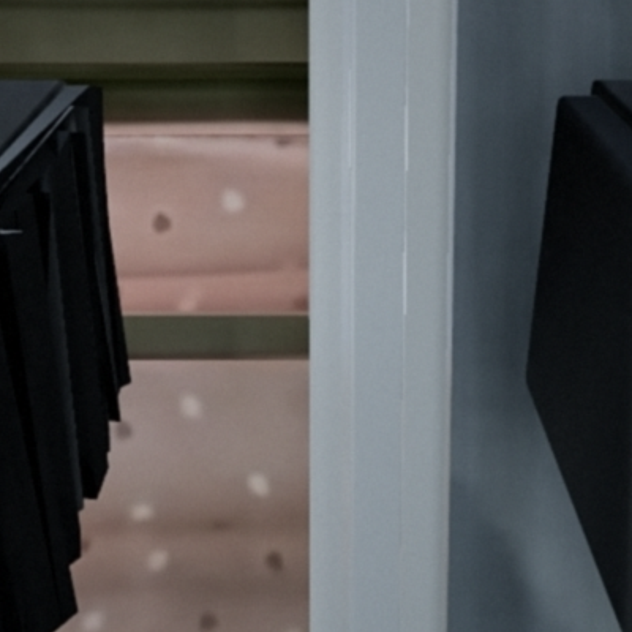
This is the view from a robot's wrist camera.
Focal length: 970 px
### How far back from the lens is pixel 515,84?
Around 4.6 inches.

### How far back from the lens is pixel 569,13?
About 4.6 inches from the camera.

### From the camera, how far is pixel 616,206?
It's roughly 2.5 inches from the lens.

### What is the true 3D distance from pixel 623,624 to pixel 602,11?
~3.1 inches

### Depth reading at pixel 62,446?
I'd say 2.6 inches.

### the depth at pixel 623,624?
The camera is 2.5 inches from pixel 623,624.

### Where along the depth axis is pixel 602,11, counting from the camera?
It's roughly 4.6 inches from the lens.

